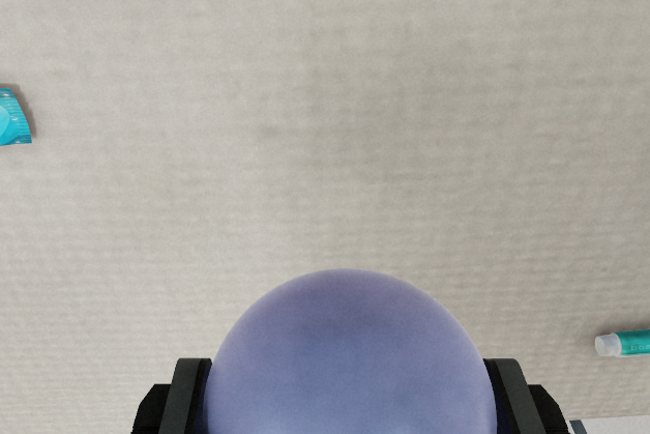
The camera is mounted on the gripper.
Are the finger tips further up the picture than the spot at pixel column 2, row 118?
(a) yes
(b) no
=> b
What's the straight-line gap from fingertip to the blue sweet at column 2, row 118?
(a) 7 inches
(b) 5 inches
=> a
